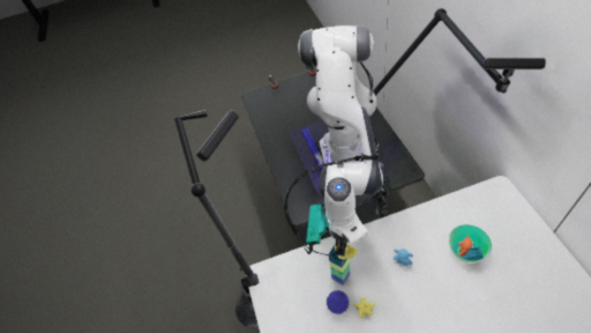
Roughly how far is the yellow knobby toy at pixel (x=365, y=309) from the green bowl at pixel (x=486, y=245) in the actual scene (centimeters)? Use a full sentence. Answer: The vector from the yellow knobby toy at pixel (x=365, y=309) to the green bowl at pixel (x=486, y=245) has a length of 53 cm.
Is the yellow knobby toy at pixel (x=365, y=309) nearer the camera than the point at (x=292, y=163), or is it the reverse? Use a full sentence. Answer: Of the two, the yellow knobby toy at pixel (x=365, y=309) and the point at (x=292, y=163), the one nearest the camera is the yellow knobby toy at pixel (x=365, y=309).
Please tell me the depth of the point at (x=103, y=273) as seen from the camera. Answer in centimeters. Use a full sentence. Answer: The point at (x=103, y=273) lies at roughly 259 cm from the camera.
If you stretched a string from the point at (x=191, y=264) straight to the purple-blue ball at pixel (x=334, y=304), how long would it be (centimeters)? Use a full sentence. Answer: From the point at (x=191, y=264) to the purple-blue ball at pixel (x=334, y=304) it is 135 cm.
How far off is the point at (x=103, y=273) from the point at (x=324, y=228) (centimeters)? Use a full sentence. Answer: The point at (x=103, y=273) lies at a distance from the point at (x=324, y=228) of about 197 cm.
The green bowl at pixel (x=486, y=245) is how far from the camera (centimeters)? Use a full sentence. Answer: From the viewpoint of this photo, the green bowl at pixel (x=486, y=245) is 154 cm away.
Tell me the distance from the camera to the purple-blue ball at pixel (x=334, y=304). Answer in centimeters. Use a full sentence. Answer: The camera depth at the purple-blue ball at pixel (x=334, y=304) is 146 cm.
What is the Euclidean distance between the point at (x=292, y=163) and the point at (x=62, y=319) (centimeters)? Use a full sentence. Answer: Between the point at (x=292, y=163) and the point at (x=62, y=319), the distance is 177 cm.
